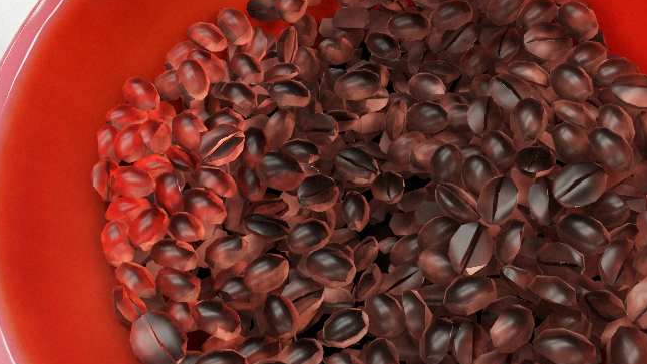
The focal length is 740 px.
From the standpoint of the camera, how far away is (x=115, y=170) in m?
0.170

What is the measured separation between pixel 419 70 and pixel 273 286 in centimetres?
6.7

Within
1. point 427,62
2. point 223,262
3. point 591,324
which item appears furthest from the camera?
point 427,62

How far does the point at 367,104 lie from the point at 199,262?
0.053 meters

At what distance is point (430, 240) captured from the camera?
0.159 m

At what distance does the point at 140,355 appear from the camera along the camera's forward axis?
15.0cm

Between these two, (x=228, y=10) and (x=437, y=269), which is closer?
(x=437, y=269)

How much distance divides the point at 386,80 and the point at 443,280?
0.057m

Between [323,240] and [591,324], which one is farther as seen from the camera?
[323,240]

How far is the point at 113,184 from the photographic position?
0.542ft

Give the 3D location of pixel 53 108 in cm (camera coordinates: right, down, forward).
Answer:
(-6.0, -1.6, 16.4)

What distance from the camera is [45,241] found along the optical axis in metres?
0.153

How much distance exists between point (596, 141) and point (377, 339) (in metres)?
0.059

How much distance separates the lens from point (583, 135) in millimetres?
151

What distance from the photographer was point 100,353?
0.144m

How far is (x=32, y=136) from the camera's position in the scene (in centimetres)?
15.9

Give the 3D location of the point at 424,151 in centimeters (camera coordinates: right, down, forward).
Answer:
(2.3, -0.7, 17.0)

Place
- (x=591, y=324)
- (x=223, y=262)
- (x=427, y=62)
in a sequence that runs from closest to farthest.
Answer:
(x=591, y=324)
(x=223, y=262)
(x=427, y=62)

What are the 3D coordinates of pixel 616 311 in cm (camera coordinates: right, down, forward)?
(5.3, 2.3, 13.4)

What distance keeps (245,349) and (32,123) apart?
0.066 meters

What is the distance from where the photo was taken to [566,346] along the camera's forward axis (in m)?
0.128

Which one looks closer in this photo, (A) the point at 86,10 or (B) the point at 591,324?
(B) the point at 591,324

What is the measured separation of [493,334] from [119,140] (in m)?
0.092
